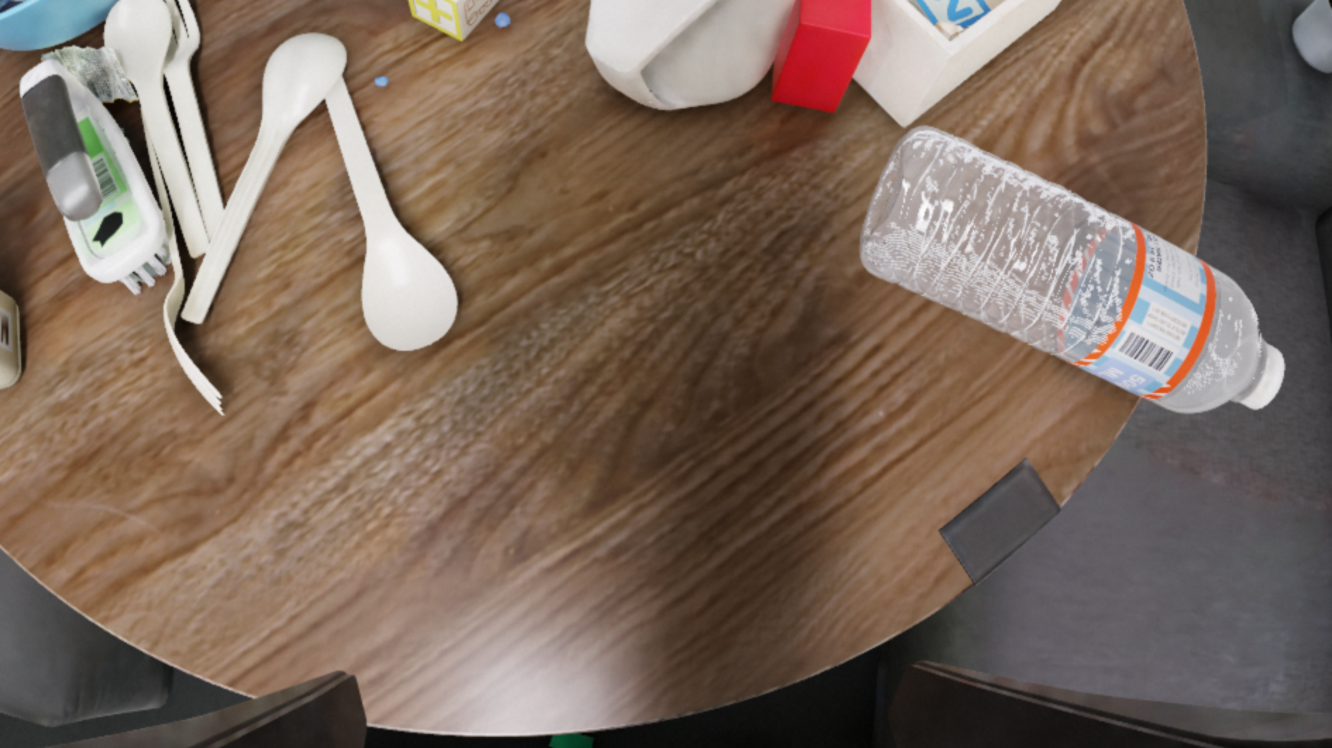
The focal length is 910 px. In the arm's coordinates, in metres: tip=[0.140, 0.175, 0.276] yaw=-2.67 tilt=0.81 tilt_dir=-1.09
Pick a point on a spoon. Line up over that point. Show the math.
Spoon: pixel (415, 303)
Spot straight below the gripper: (593, 642)
Error right in the image ≈ -0.070 m
Error up in the image ≈ 0.131 m
Image right, in the arm's axes = (cos(yaw), sin(yaw)) = (cos(-2.67), sin(-2.67)) = (-0.891, -0.454)
Image up, in the arm's axes = (-sin(yaw), cos(yaw)) = (0.454, -0.891)
Move = error right · image right + error up · image up = -0.070 · (-0.891, -0.454) + 0.131 · (0.454, -0.891) = (0.122, -0.085) m
Target = tip + move = (0.140, 0.175) + (0.122, -0.085) = (0.262, 0.090) m
Distance to move = √(0.122² + (-0.085)²) = 0.149 m
Lined up to begin with (within 0.02 m)? 0.149 ≥ 0.02, so no
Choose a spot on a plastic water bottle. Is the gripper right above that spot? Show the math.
Plastic water bottle: pixel (1069, 283)
Spot straight below the gripper: (593, 642)
Error right in the image ≈ 0.175 m
Error up in the image ≈ 0.122 m
Image right, in the arm's axes = (cos(yaw), sin(yaw)) = (cos(-2.67), sin(-2.67)) = (-0.891, -0.454)
Image up, in the arm's axes = (-sin(yaw), cos(yaw)) = (0.454, -0.891)
Move = error right · image right + error up · image up = 0.175 · (-0.891, -0.454) + 0.122 · (0.454, -0.891) = (-0.101, -0.188) m
Target = tip + move = (0.140, 0.175) + (-0.101, -0.188) = (0.039, -0.013) m
Distance to move = √((-0.101)² + (-0.188)²) = 0.213 m
Lined up (within 0.02 m)? 0.213 ≥ 0.02, so no
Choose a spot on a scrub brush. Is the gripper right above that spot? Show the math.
Scrub brush: pixel (86, 188)
Spot straight below the gripper: (593, 642)
Error right in the image ≈ -0.189 m
Error up in the image ≈ 0.158 m
Image right, in the arm's axes = (cos(yaw), sin(yaw)) = (cos(-2.67), sin(-2.67)) = (-0.891, -0.454)
Image up, in the arm's axes = (-sin(yaw), cos(yaw)) = (0.454, -0.891)
Move = error right · image right + error up · image up = -0.189 · (-0.891, -0.454) + 0.158 · (0.454, -0.891) = (0.240, -0.055) m
Target = tip + move = (0.140, 0.175) + (0.240, -0.055) = (0.380, 0.120) m
Distance to move = √(0.240² + (-0.055)²) = 0.246 m
Lined up (within 0.02 m)? 0.246 ≥ 0.02, so no
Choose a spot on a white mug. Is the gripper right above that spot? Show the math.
White mug: pixel (673, 45)
Spot straight below the gripper: (593, 642)
Error right in the image ≈ 0.030 m
Error up in the image ≈ 0.218 m
Image right, in the arm's axes = (cos(yaw), sin(yaw)) = (cos(-2.67), sin(-2.67)) = (-0.891, -0.454)
Image up, in the arm's axes = (-sin(yaw), cos(yaw)) = (0.454, -0.891)
Move = error right · image right + error up · image up = 0.030 · (-0.891, -0.454) + 0.218 · (0.454, -0.891) = (0.072, -0.208) m
Target = tip + move = (0.140, 0.175) + (0.072, -0.208) = (0.212, -0.033) m
Distance to move = √(0.072² + (-0.208)²) = 0.220 m
Lined up (within 0.02 m)? 0.220 ≥ 0.02, so no
